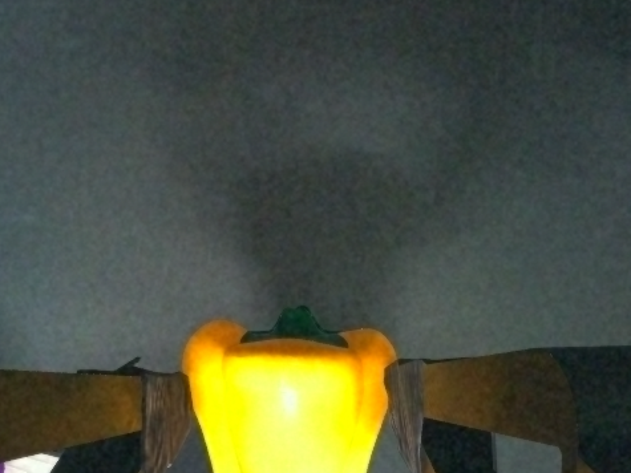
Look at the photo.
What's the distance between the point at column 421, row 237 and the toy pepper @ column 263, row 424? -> About 3.4 in.
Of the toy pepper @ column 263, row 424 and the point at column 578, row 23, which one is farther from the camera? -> The point at column 578, row 23.
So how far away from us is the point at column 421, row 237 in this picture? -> About 6.9 in.
